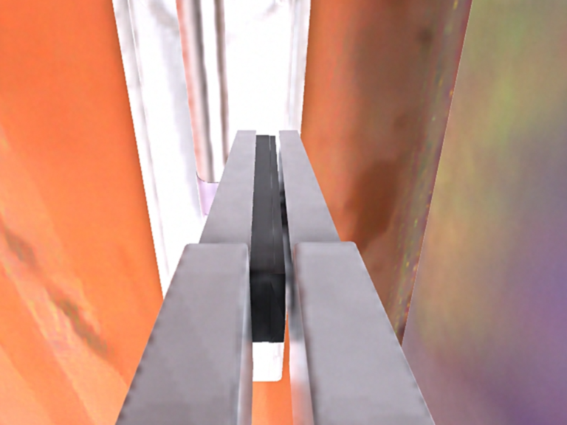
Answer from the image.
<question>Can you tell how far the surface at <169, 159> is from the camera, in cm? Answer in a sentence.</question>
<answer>In this image, the depth of the surface at <169, 159> is roughly 26.0 cm.</answer>
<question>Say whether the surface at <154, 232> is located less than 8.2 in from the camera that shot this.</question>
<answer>no</answer>
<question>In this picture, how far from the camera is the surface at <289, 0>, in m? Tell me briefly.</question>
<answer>The surface at <289, 0> is at a depth of 0.212 m.</answer>
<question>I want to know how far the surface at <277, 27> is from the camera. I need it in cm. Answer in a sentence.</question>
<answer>The camera sees the surface at <277, 27> at a depth of 21.9 cm.</answer>
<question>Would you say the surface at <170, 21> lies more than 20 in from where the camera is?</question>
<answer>no</answer>
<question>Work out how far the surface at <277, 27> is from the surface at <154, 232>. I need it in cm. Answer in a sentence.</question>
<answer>The vector from the surface at <277, 27> to the surface at <154, 232> has a length of 18.0 cm.</answer>
